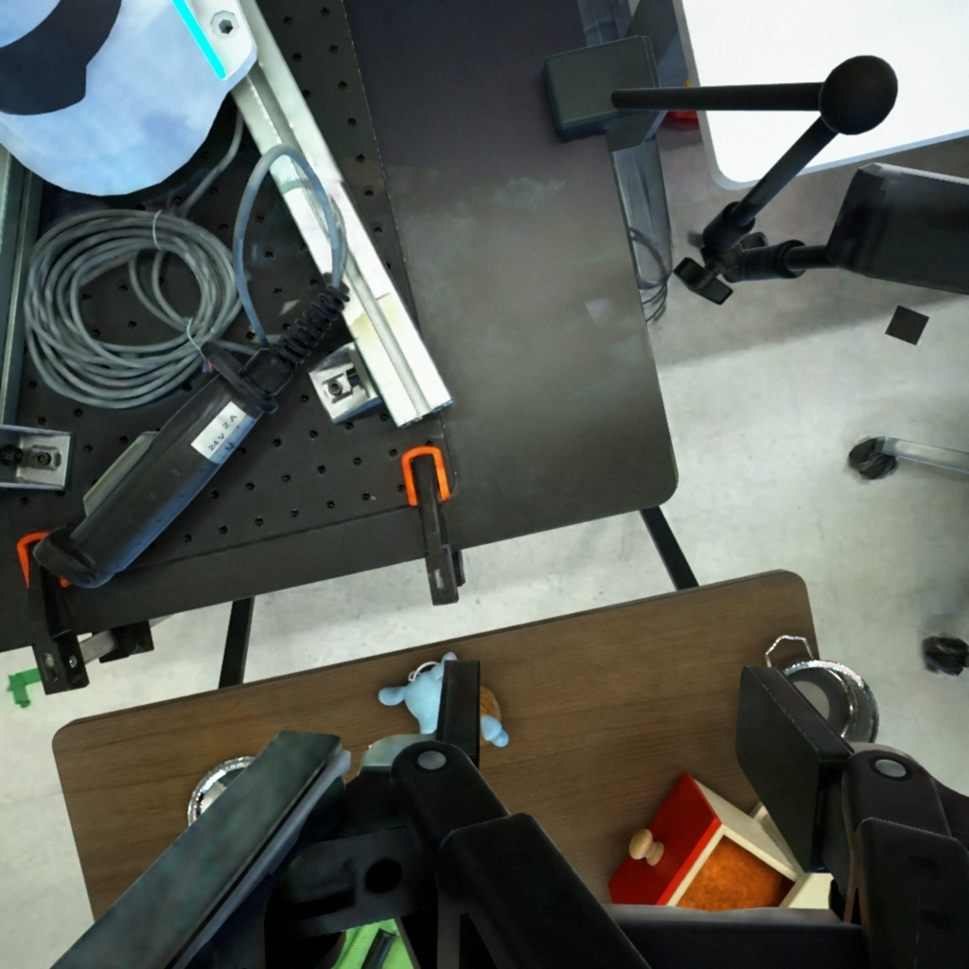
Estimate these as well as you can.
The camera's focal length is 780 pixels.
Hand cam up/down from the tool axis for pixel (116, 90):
Up
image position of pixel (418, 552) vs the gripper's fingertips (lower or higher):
Higher
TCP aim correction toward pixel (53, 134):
25.1 centimetres left, then 17.9 centimetres up
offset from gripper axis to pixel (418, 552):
7.0 centimetres left, then 7.7 centimetres down
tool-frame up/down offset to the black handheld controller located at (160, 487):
1.9 centimetres down
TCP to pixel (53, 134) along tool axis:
28.6 centimetres
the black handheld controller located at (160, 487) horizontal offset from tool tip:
22.7 centimetres left
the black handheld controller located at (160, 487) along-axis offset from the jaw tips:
32.7 centimetres
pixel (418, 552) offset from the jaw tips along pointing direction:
38.2 centimetres
